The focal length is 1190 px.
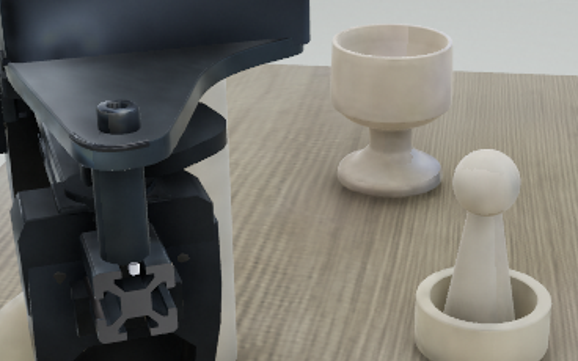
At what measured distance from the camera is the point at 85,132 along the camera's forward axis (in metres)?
0.150

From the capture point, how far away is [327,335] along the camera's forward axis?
0.370 meters

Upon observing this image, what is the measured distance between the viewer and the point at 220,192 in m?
0.327

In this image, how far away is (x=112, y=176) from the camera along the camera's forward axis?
15.0 cm

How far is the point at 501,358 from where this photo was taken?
13.51 inches

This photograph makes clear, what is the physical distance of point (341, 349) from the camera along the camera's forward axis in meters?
0.363

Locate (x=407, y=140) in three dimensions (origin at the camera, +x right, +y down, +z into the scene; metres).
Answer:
(0.047, -0.016, 0.469)

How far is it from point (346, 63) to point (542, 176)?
98 mm

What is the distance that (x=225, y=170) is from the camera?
32.8 cm

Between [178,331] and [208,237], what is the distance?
1.5cm

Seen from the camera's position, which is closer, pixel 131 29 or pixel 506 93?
pixel 131 29

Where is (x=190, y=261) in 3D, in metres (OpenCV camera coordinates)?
(-0.014, 0.011, 0.170)

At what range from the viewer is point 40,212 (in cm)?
16.3

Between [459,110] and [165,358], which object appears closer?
[165,358]

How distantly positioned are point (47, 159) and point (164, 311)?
0.188 ft

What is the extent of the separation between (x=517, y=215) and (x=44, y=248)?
30.9 centimetres
